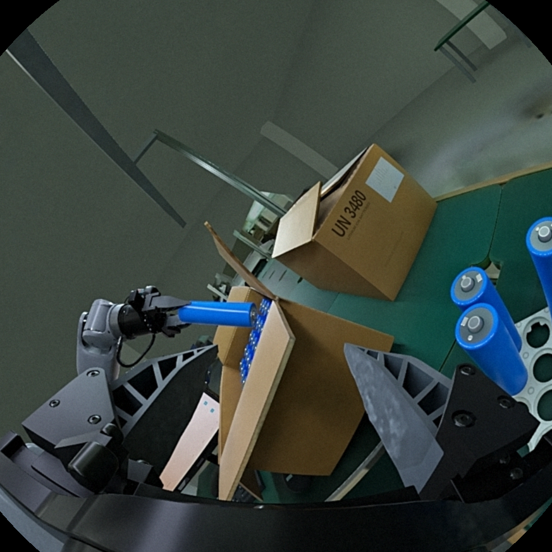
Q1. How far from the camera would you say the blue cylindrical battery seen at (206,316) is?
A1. 38.8 cm

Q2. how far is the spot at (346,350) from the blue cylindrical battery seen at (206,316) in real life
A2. 31.6 cm

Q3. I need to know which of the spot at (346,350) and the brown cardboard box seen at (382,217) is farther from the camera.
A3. the brown cardboard box seen at (382,217)

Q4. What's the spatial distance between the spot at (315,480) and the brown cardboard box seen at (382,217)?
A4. 56.7 cm

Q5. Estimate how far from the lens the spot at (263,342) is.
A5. 27.3 cm

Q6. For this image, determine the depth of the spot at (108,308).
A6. 45.0 cm

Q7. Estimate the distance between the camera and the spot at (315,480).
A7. 36.5 cm

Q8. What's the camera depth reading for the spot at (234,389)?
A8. 62.1 cm

